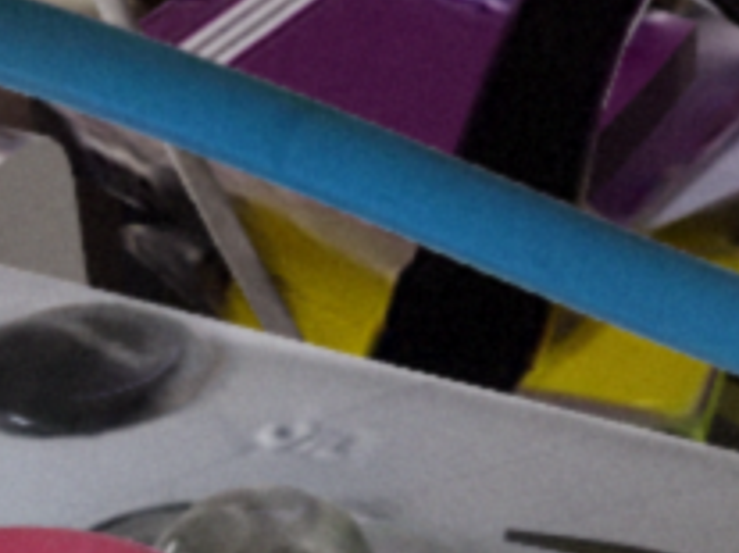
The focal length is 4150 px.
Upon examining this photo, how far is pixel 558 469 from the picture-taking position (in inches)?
14.37

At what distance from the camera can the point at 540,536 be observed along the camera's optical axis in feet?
1.120

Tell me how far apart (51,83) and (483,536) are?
56 mm

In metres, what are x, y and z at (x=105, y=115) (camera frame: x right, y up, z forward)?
(-0.023, 0.014, 0.367)

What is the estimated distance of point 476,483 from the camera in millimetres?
363

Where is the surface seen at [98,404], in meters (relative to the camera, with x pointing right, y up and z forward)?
(-0.025, -0.012, 0.376)

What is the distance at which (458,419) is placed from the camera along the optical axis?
0.374m

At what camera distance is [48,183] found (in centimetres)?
43.3

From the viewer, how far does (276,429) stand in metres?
0.374

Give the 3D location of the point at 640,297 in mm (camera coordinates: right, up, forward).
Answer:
(23, -2, 356)

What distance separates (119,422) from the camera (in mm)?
376

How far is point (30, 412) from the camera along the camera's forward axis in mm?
377

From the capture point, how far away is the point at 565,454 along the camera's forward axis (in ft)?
1.205
